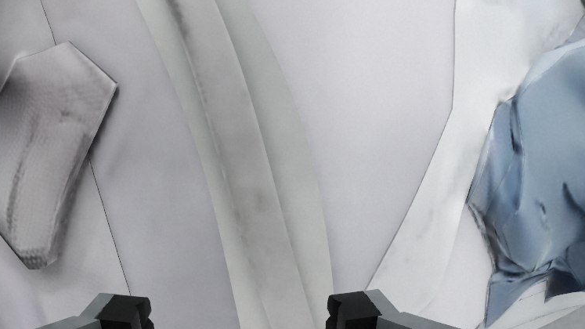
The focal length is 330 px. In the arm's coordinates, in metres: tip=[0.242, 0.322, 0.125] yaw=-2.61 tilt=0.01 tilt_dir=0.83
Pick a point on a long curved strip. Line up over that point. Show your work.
Long curved strip: at (214, 42)
Spot straight below the gripper: (242, 225)
Offset right in the picture: about -0.015 m
Offset up in the picture: about 0.106 m
Picture right, in the arm's axes = (cos(yaw), sin(yaw)) = (cos(-2.61), sin(-2.61)) = (-0.862, -0.507)
Picture up, in the arm's axes = (-sin(yaw), cos(yaw)) = (0.507, -0.862)
Move = offset right * picture right + offset up * picture up = -0.015 * (-0.862, -0.507) + 0.106 * (0.507, -0.862) = (0.067, -0.084) m
Target = tip + move = (0.242, 0.322) + (0.067, -0.084) = (0.309, 0.238) m
Length of the move = sqrt(0.067^2 + (-0.084)^2) = 0.107 m
Already lined up (within 0.02 m)? 0.107 >= 0.02, so no
